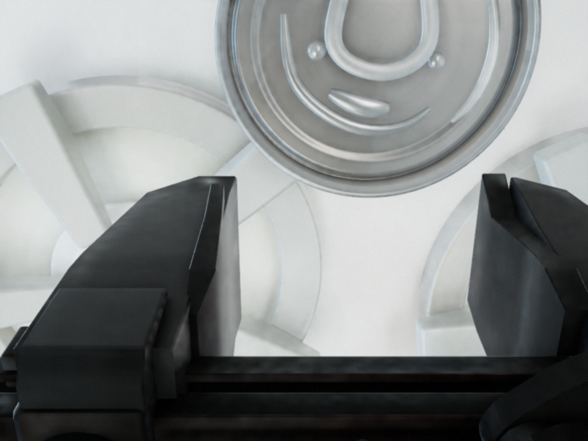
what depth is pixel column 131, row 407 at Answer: 0.064 metres
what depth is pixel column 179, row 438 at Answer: 0.069 metres
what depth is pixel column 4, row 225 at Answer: 0.230 metres
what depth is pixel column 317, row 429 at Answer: 0.068 metres
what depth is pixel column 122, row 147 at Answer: 0.223 metres
